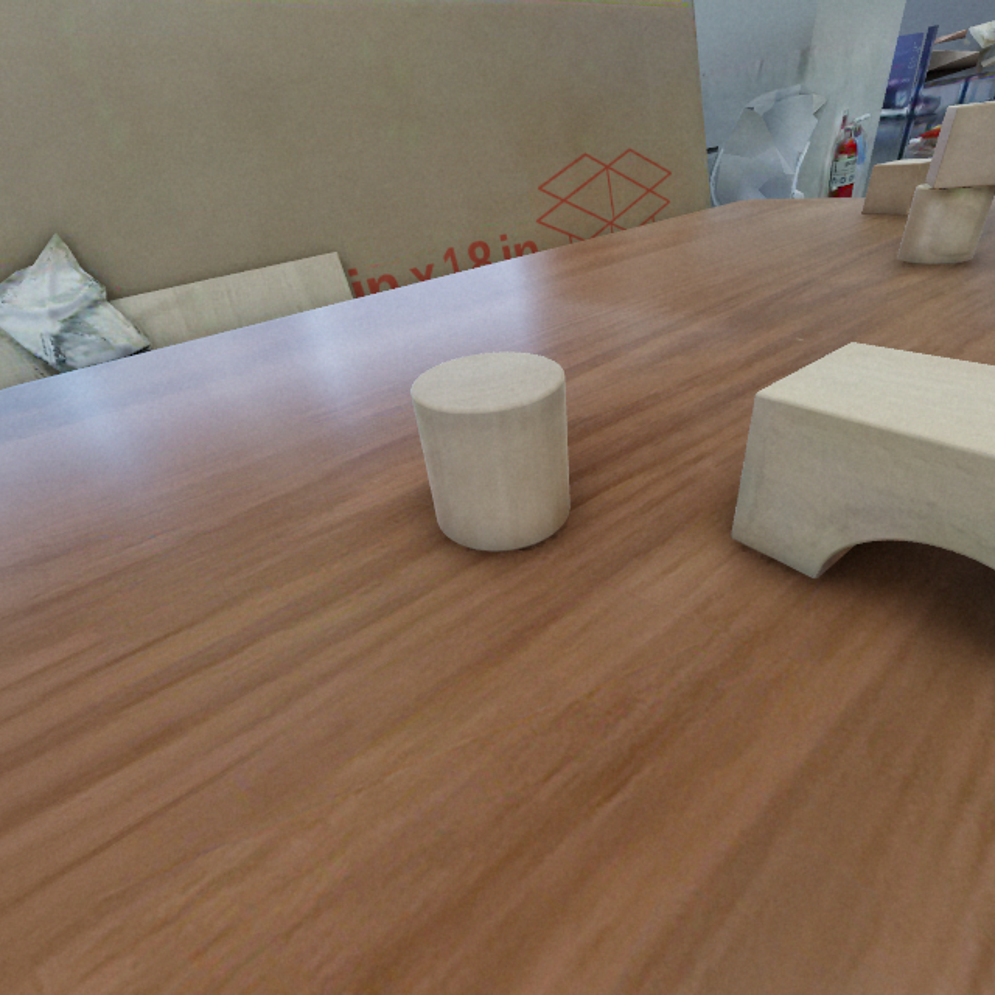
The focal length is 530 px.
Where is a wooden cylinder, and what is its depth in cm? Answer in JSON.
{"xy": [493, 409], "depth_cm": 8.6}
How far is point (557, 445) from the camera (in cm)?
9.6
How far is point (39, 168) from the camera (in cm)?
25.3
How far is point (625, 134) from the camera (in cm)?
44.1
